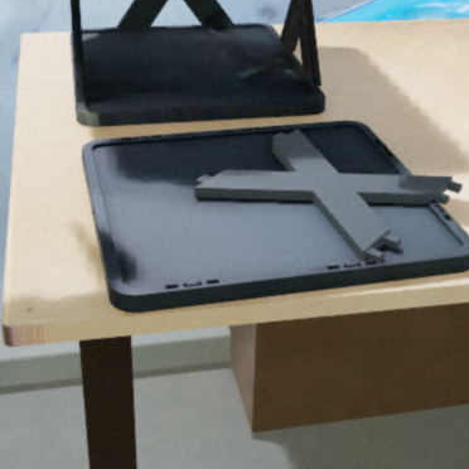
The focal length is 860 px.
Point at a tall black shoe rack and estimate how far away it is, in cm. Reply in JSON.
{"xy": [119, 63], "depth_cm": 94.3}
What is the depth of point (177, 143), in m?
0.765
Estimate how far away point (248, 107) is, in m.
0.839
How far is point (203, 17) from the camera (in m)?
1.060
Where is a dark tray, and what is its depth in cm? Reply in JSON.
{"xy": [182, 266], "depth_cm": 58.9}
